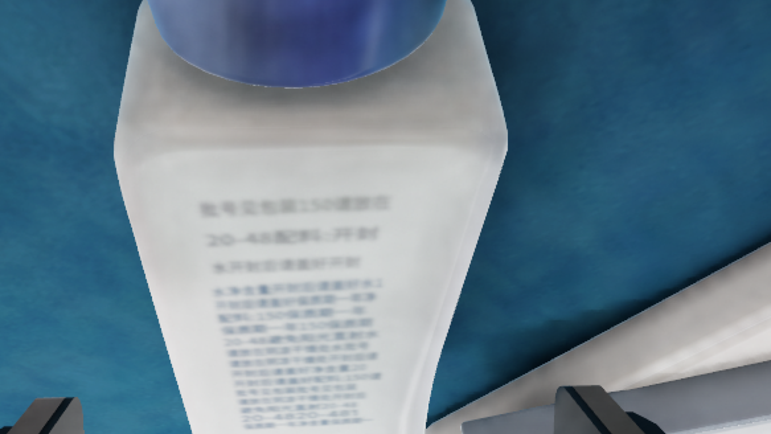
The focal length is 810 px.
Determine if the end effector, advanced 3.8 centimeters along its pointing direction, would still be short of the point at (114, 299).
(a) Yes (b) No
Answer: (a)
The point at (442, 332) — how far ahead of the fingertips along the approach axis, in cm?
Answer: 1.2 centimeters
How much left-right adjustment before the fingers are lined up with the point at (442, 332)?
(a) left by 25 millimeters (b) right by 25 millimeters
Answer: (b)
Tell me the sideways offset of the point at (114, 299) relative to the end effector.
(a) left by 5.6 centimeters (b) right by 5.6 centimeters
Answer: (a)
